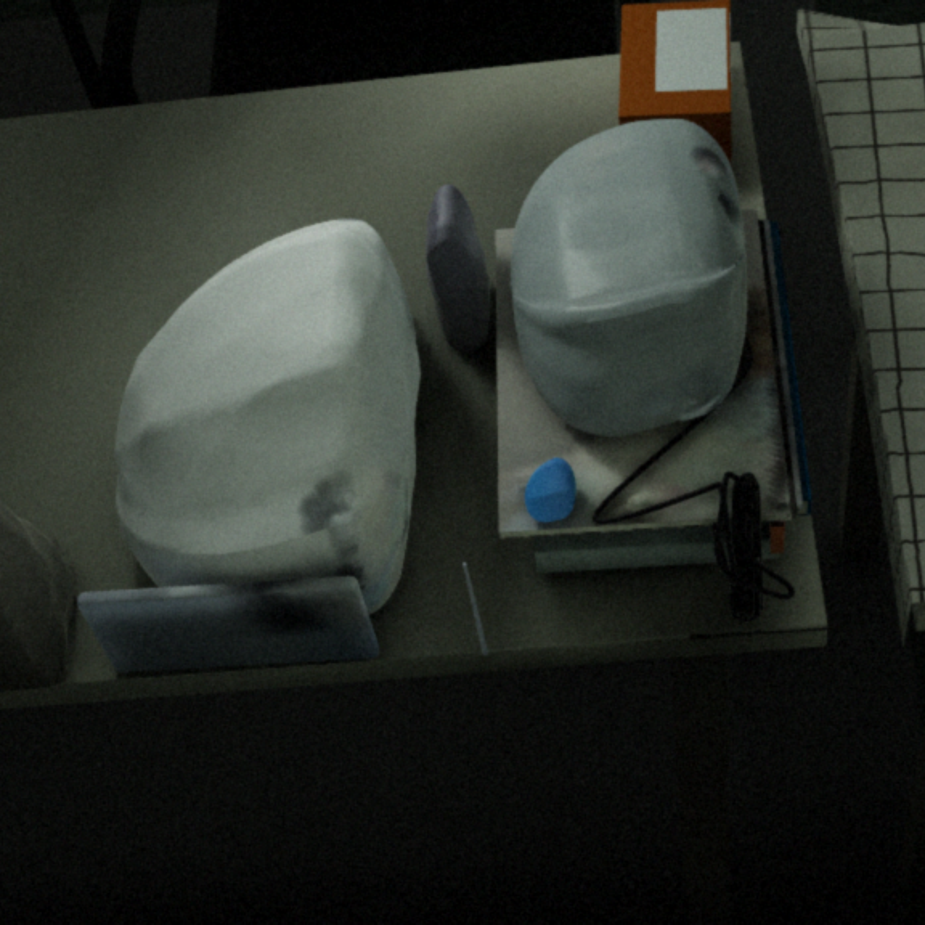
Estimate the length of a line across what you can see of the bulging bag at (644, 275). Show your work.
Physical span ≈ 17.7 cm
Edges: (512, 297), (746, 260)
Apparent span = √((746 - 512)² + (297 - 260)²) = 237 px
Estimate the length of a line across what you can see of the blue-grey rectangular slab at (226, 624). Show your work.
Physical span ≈ 19.9 cm
Edges: (94, 633), (369, 616)
Apparent span = √((369 - 94)² + (633 - 616)²) = 276 px
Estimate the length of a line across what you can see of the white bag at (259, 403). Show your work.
Physical span ≈ 21.8 cm
Edges: (125, 387), (414, 423)
Apparent span = √((414 - 125)² + (423 - 387)²) = 291 px
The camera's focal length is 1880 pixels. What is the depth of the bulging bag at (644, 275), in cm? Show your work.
Distance from the camera = focal length · physical span / apparent span = 1880 · 17.7 / 237 = 140.4 cm
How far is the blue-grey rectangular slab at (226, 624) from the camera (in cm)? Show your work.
Distance from the camera = focal length · physical span / apparent span = 1880 · 19.9 / 276 = 135.6 cm
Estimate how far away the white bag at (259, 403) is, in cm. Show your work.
Distance from the camera = focal length · physical span / apparent span = 1880 · 21.8 / 291 = 140.8 cm
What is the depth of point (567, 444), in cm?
138.6
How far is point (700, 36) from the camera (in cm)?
159.3
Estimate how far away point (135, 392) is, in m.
1.389
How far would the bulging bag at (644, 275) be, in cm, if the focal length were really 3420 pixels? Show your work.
Distance from the camera = focal length · physical span / apparent span = 3420 · 17.7 / 237 = 255.4 cm
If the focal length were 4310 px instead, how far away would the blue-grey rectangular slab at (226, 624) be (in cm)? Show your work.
Distance from the camera = focal length · physical span / apparent span = 4310 · 19.9 / 276 = 310.8 cm
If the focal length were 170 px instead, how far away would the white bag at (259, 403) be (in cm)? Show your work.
Distance from the camera = focal length · physical span / apparent span = 170 · 21.8 / 291 = 12.7 cm
